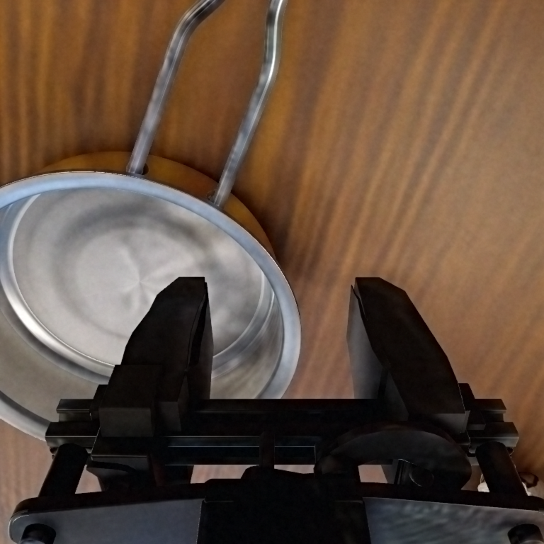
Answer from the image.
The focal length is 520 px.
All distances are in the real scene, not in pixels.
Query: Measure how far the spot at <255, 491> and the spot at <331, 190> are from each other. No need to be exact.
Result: 9cm
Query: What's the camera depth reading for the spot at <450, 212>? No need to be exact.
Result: 15cm
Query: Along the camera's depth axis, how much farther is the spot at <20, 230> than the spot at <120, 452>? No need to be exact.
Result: 5cm
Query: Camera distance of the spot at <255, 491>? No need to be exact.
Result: 9cm
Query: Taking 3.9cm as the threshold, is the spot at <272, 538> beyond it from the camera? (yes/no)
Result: yes
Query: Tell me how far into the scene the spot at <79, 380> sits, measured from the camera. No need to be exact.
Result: 18cm
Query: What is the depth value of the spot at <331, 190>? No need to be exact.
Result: 15cm
